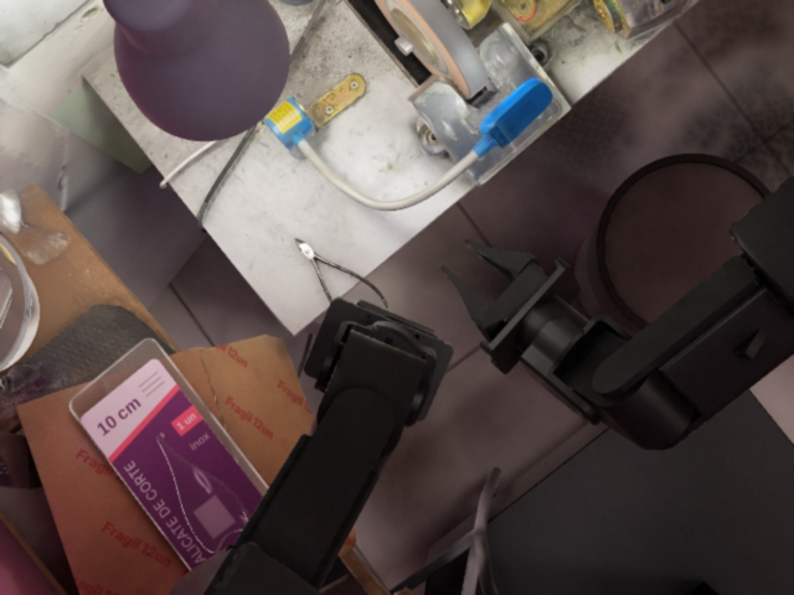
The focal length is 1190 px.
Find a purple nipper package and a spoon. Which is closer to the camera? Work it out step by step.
Purple nipper package: at (174, 481), depth ≈ 100.6 cm
Spoon: at (35, 248), depth ≈ 116.2 cm
Depths: 100.6 < 116.2
Closer: purple nipper package
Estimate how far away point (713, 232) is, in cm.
157.4
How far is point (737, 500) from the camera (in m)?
1.766
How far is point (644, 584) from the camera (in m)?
1.765
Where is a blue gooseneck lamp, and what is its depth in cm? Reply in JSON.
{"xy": [279, 120], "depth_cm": 107.5}
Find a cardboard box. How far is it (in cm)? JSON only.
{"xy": [92, 544], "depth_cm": 101.4}
